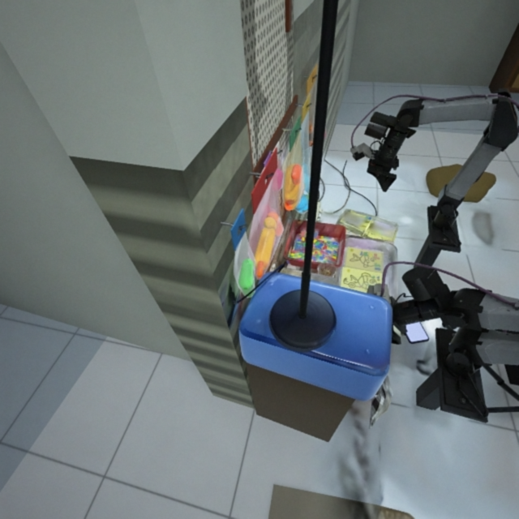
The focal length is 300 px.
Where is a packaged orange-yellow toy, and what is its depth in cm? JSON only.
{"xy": [269, 216], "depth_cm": 55.5}
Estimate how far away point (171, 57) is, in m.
0.26
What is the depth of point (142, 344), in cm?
113.3
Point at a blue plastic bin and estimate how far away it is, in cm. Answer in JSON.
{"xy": [340, 371], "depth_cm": 46.9}
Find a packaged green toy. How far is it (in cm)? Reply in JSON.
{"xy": [241, 268], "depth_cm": 47.6}
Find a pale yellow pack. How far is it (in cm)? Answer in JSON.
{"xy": [375, 257], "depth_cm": 100.0}
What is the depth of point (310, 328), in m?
0.48
